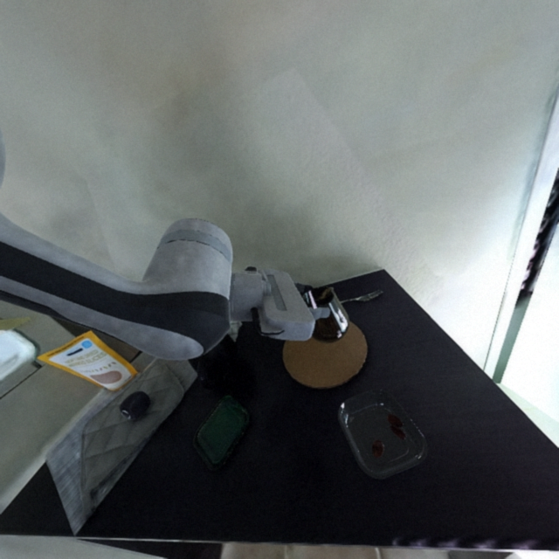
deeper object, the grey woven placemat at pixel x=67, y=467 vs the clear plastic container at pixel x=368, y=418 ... grey woven placemat
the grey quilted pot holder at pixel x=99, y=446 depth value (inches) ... 15
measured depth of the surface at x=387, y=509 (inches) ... 8
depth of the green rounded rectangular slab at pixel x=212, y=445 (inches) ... 13
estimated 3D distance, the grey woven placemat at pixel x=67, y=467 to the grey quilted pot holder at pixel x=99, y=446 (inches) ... 3
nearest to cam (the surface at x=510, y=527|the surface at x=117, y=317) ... surface at x=117, y=317
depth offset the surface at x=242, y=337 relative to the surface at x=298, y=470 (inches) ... 11
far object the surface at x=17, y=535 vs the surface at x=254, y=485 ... surface at x=17, y=535
